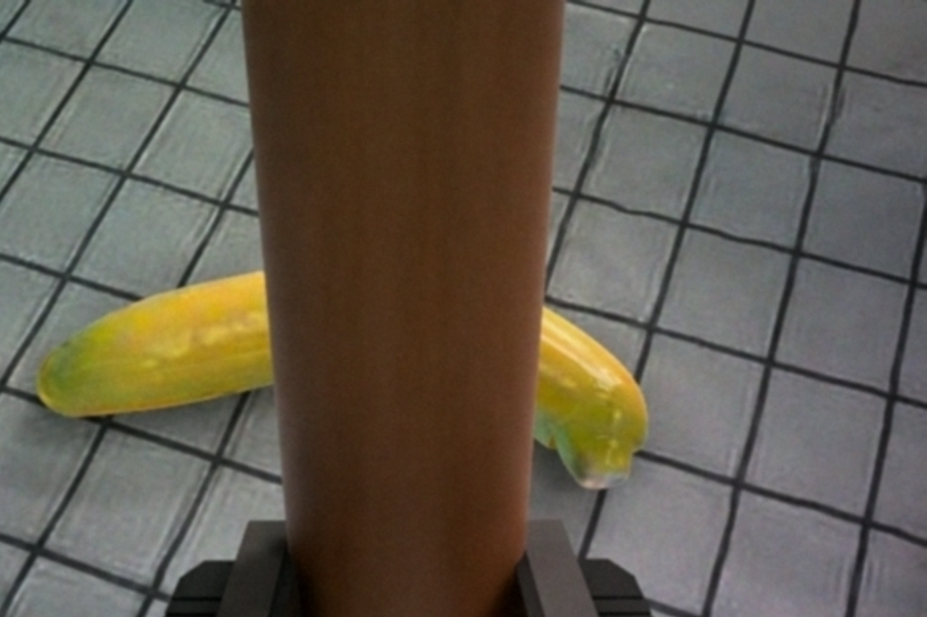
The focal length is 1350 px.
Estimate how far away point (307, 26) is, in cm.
9.9
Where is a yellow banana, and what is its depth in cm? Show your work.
Location: (218, 337)
Opposite edges: (143, 299), (166, 407)
Size in pixels = sqrt((166 - 143)^2 + (407 - 299)^2) = 110 px
Real size: about 3.5 cm
Distance = focal length * real size / size in pixels = 1350 * 3.5 / 110 = 43.0 cm
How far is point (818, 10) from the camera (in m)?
0.521
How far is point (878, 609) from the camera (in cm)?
38.6
